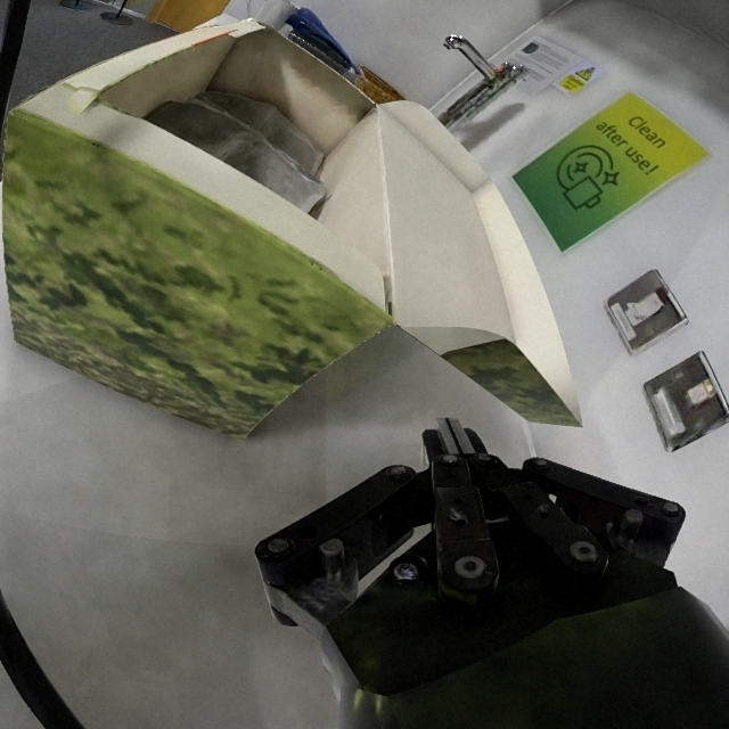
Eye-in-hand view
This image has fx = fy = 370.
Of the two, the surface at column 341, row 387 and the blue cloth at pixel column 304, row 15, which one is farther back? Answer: the blue cloth at pixel column 304, row 15
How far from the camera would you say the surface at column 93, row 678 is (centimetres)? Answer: about 8.2 cm
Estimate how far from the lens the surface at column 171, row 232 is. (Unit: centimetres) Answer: about 8.5 cm
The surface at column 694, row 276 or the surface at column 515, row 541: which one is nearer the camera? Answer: the surface at column 515, row 541
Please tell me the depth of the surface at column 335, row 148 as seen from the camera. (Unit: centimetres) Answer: about 29.0 cm
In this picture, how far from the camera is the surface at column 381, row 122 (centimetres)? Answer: about 22.7 cm
